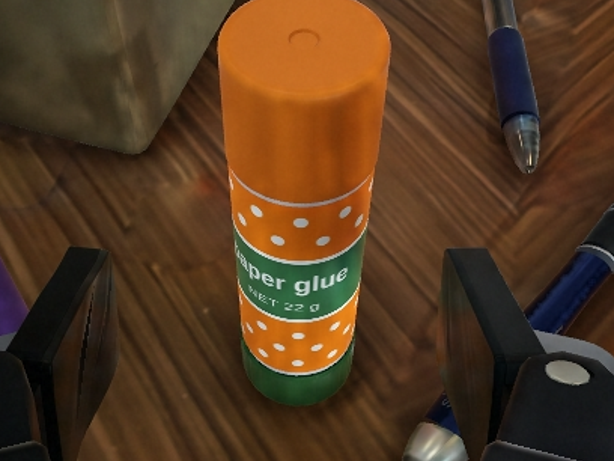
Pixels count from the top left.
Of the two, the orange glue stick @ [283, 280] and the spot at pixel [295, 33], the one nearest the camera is the spot at pixel [295, 33].
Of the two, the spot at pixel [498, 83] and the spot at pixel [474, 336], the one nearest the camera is the spot at pixel [474, 336].
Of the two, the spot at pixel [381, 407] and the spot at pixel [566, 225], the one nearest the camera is the spot at pixel [381, 407].
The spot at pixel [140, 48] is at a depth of 9.0 inches.
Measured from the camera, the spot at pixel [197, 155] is 10.0 inches away.
